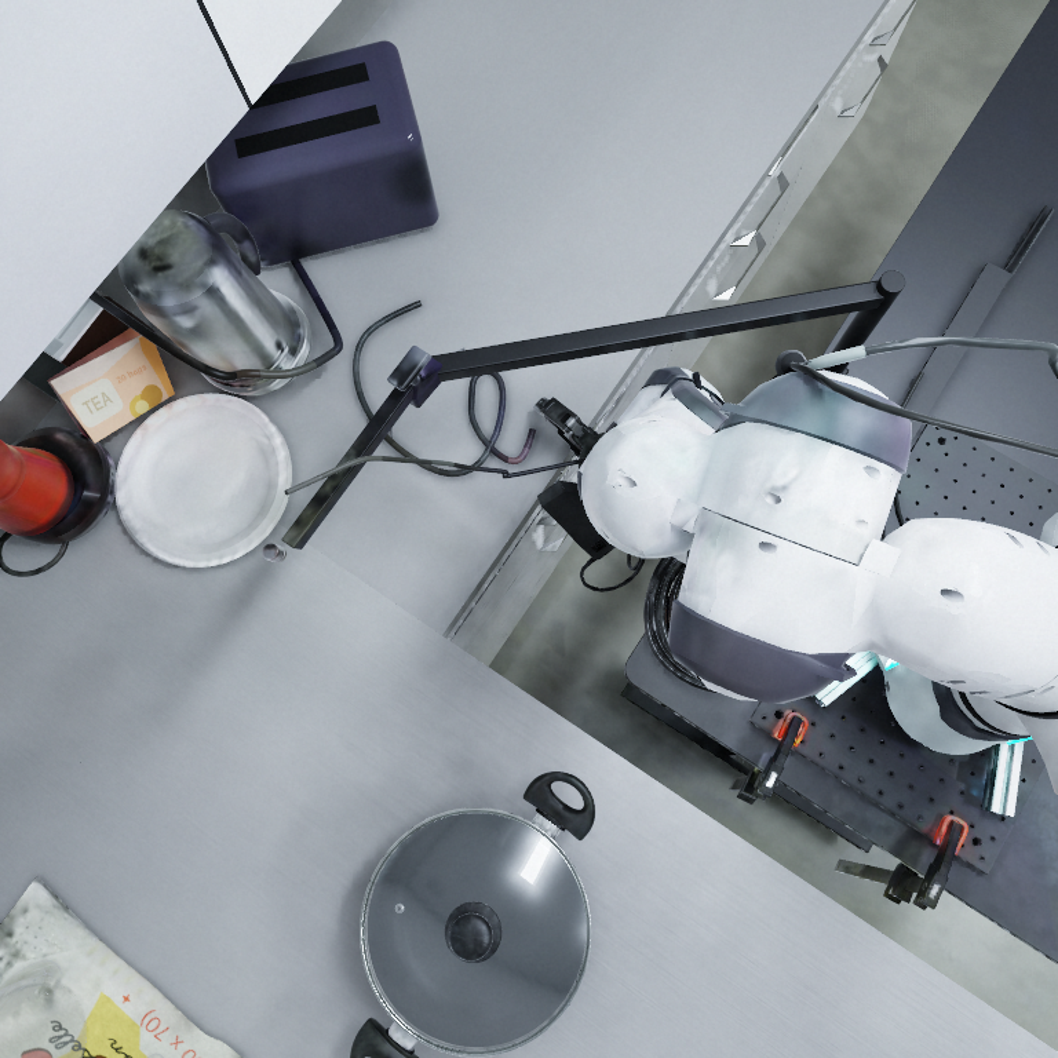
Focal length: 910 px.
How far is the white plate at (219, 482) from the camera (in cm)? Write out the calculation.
Physical size ≈ 23.7 cm
Edges: (139, 545), (268, 416)
Size in the image = √((268 - 139)² + (545 - 416)²) = 182 px
Depth = focal length × physical size / size in the image = 910 × 23.7 / 182 = 118.5 cm
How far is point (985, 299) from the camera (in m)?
1.189
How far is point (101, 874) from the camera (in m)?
1.101
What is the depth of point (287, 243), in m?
1.239
